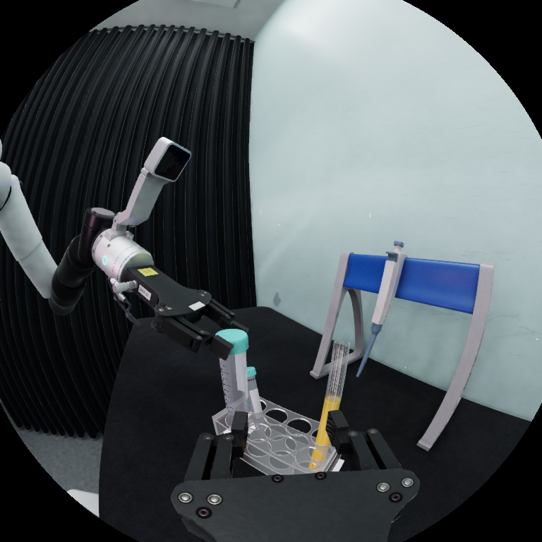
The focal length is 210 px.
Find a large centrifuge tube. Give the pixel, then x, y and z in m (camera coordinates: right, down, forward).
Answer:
[234, 387], at (-0.037, 0.120, 0.188)

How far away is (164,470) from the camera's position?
157mm

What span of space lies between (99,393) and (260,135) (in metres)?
1.585

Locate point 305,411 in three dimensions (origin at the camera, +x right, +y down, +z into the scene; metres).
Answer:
(0.061, 0.247, 0.303)

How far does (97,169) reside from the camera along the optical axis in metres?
0.667

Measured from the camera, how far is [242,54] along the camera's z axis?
0.941 meters

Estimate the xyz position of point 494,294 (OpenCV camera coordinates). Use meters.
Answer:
(0.388, 0.041, 0.208)

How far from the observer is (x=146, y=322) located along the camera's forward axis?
0.700 m

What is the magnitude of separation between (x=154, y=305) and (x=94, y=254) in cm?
12.3

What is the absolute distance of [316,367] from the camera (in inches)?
16.31

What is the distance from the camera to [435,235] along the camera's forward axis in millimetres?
314

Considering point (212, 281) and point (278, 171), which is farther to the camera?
point (212, 281)

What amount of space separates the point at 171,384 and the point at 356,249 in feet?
1.787

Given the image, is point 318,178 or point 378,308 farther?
point 318,178

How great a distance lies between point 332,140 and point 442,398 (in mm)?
721

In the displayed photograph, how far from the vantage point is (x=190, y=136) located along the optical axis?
880 mm

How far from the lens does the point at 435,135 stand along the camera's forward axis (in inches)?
10.42

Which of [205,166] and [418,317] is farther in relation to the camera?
[205,166]
